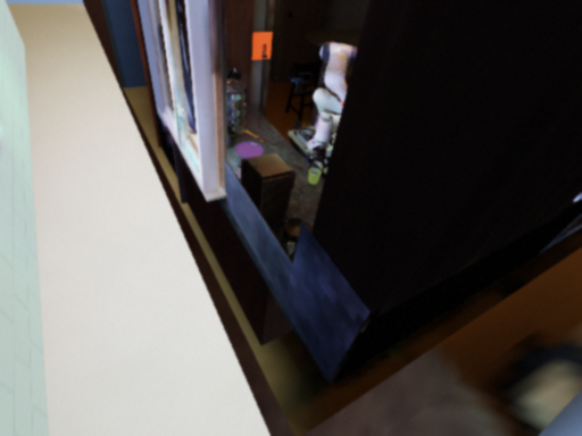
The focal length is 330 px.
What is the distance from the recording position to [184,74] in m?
1.923

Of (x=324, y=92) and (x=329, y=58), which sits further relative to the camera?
(x=324, y=92)

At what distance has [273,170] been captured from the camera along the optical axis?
4.926 feet

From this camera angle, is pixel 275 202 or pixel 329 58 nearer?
pixel 275 202

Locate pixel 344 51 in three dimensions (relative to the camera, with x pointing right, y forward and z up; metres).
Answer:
(0.297, 1.809, 0.915)

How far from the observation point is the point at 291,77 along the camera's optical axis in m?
2.471

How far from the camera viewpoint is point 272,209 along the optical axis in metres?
1.610

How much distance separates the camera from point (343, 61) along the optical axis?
1.754 m

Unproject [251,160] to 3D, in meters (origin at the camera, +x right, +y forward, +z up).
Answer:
(-0.182, 1.526, 0.266)

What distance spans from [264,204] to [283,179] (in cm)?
15.0

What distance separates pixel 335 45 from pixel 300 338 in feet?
5.030

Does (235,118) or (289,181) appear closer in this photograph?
(289,181)

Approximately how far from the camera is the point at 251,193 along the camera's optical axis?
1.583m

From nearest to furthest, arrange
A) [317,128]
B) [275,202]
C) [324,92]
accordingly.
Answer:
1. [275,202]
2. [317,128]
3. [324,92]

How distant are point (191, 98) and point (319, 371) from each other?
1.677 meters

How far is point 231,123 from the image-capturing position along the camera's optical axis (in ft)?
7.295

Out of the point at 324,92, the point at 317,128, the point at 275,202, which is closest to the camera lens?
the point at 275,202

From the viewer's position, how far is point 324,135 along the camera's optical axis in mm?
1776

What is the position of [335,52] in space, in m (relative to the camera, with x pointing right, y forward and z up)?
(0.240, 1.757, 0.883)

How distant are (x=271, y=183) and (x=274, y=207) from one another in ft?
0.552

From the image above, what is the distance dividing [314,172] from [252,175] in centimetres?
57.2

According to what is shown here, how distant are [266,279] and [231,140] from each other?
3.512 ft

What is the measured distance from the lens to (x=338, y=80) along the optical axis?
1.765 m
